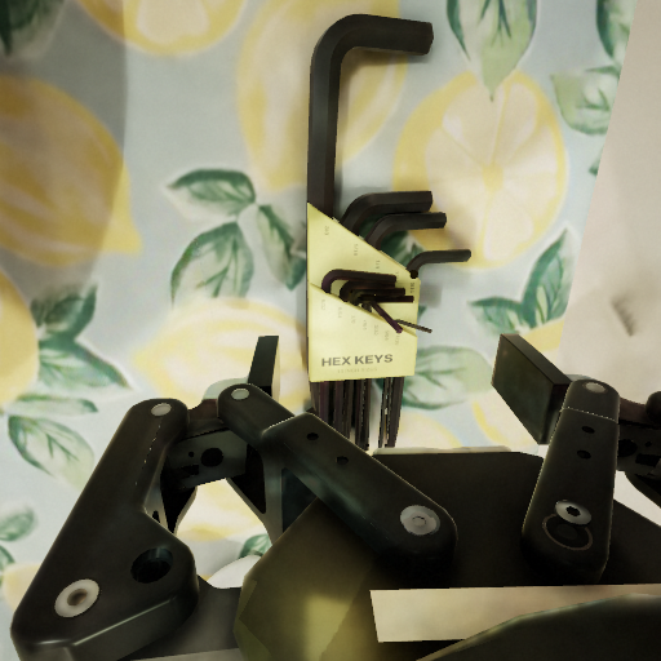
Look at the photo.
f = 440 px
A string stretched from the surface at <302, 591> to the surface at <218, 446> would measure 5 centimetres.
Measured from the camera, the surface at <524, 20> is 16 centimetres away.
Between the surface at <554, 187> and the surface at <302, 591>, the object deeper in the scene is the surface at <554, 187>.
